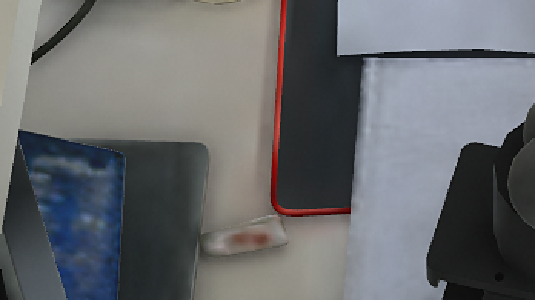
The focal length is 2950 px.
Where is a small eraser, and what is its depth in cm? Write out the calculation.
Position in the image: (229, 242)
Opposite edges: (203, 248), (285, 228)
Size in pixels = √((285 − 203)² + (248 − 228)²) = 84 px
Actual size ≈ 4.1 cm
Distance from the camera = focal length × actual size / size in pixels = 2950 × 4.1 / 84 = 144.0 cm
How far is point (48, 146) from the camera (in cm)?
138.7
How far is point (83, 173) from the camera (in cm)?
138.8
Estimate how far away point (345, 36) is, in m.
1.466
